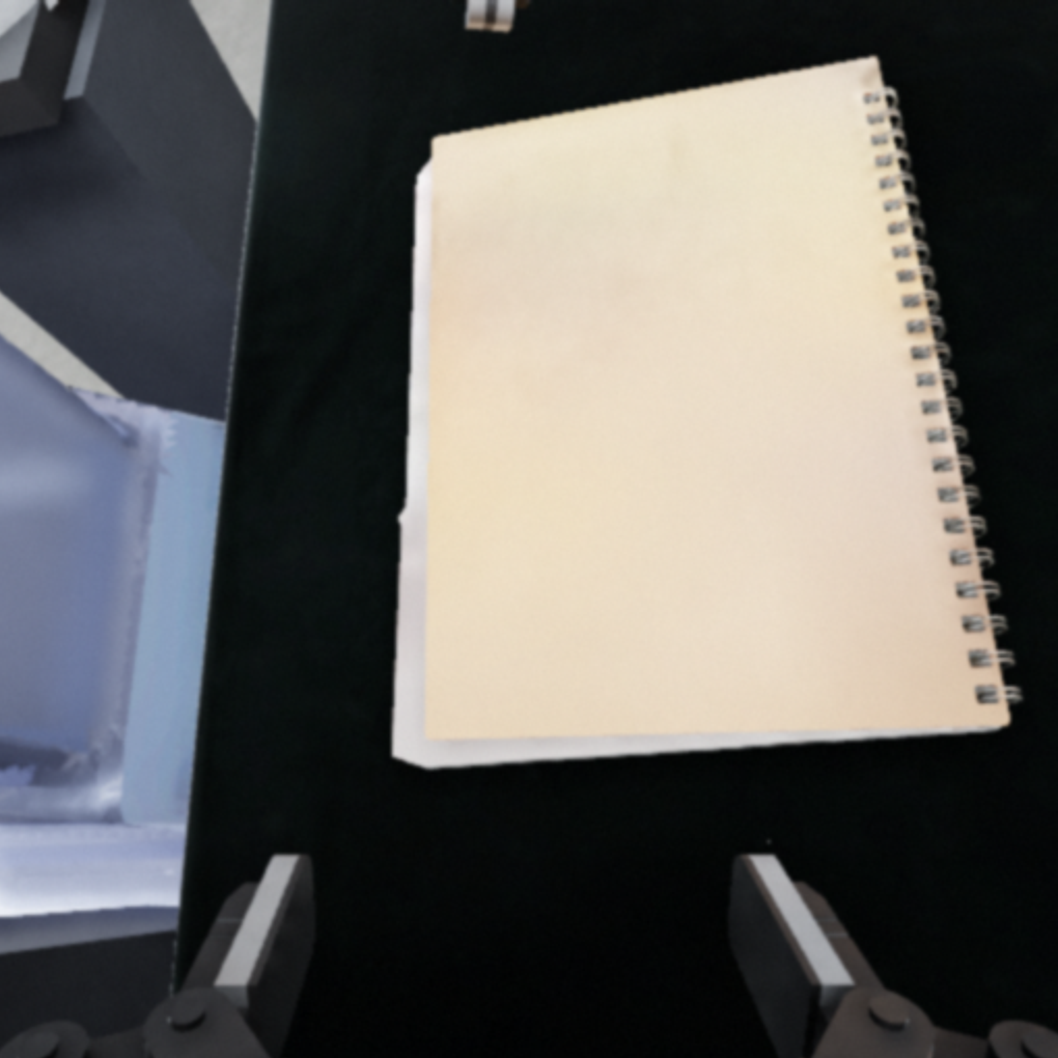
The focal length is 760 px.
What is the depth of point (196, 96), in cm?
44.0
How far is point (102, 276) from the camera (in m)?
0.456
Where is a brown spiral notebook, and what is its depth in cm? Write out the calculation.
Position in the image: (654, 314)
Opposite edges: (409, 429), (947, 393)
Span in pixels = sqrt((947 - 409)**2 + (429 - 393)**2) = 539 px
Real span ~ 15.1 cm
Depth = focal length * real span / span in pixels = 760 * 15.1 / 539 = 21.3 cm
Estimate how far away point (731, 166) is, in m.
0.241
